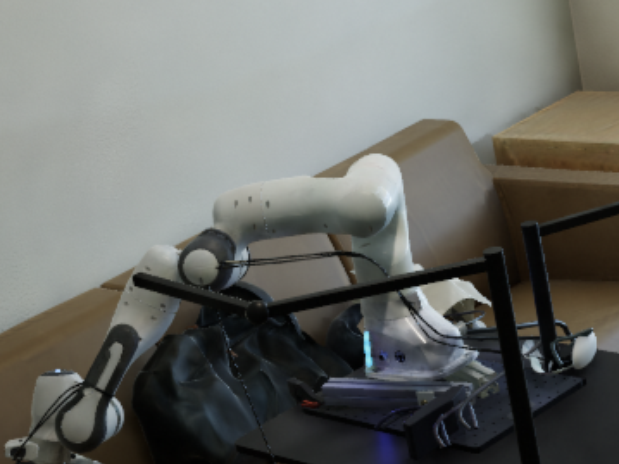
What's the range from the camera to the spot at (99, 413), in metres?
roughly 3.88 meters
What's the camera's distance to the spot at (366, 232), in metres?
roughly 3.76 meters
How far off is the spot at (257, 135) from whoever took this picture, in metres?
roughly 4.95 meters
